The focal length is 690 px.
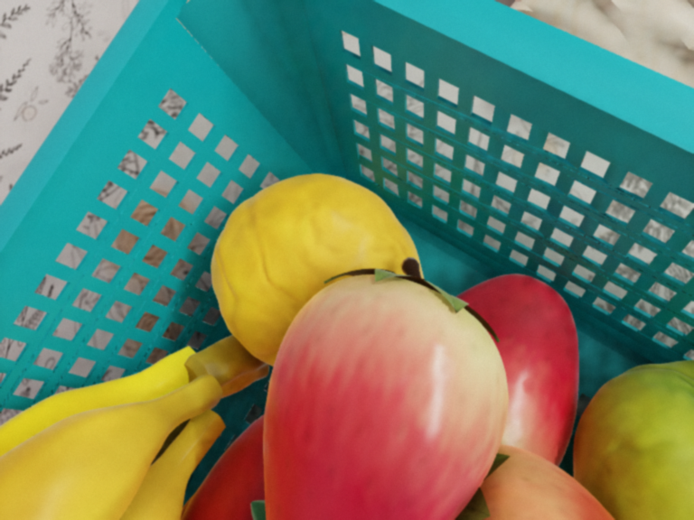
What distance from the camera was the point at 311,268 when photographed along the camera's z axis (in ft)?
0.612

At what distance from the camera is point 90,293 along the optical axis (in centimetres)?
29.3

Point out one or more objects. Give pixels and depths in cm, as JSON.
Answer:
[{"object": "red fake fruit", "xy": [434, 395], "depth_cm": 14.1}, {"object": "teal plastic basket", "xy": [490, 52], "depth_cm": 16.0}]

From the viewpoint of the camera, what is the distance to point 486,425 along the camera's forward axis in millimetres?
147

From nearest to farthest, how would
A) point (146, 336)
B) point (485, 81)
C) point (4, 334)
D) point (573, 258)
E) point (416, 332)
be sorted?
point (416, 332) < point (485, 81) < point (4, 334) < point (573, 258) < point (146, 336)

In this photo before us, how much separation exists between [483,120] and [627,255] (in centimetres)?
5.7

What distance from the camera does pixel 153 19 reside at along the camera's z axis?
0.604 feet

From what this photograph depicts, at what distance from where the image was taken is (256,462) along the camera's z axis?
0.638 ft

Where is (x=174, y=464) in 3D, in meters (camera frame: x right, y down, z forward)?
(-0.049, 0.058, 0.194)

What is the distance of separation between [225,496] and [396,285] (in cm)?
8.4

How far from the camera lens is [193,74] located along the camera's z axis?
7.91 inches

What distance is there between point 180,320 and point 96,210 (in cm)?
6.1

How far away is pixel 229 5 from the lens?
194 millimetres

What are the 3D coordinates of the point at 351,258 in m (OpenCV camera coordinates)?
(0.001, 0.000, 0.186)

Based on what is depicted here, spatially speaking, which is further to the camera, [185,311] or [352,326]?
[185,311]

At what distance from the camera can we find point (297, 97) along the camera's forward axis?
23.1cm

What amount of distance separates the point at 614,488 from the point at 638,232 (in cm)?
6.8

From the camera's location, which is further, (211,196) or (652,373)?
(211,196)
